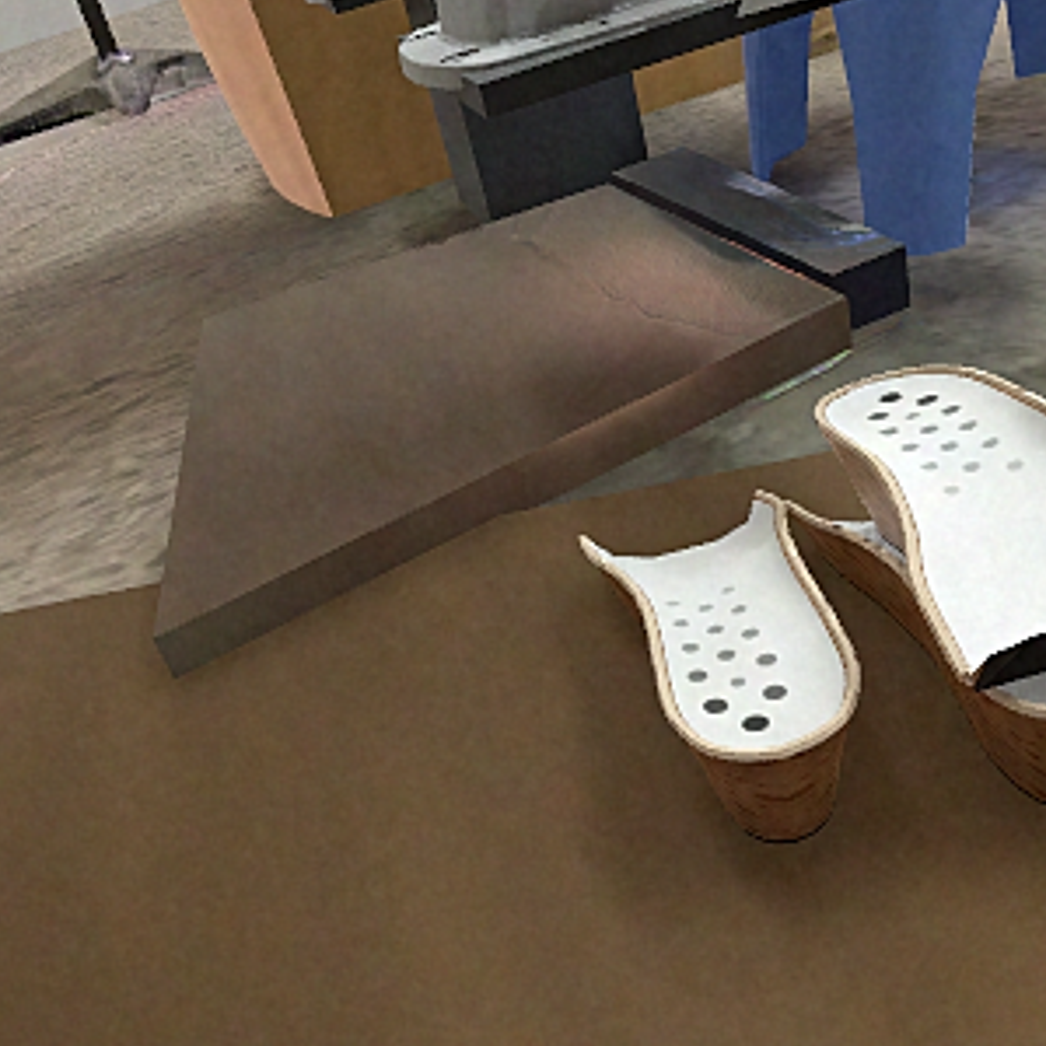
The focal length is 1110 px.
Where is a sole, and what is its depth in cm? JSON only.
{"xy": [760, 606], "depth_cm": 37.2}
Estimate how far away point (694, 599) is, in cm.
39.3
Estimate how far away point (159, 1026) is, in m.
0.339
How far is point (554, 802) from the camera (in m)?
0.374
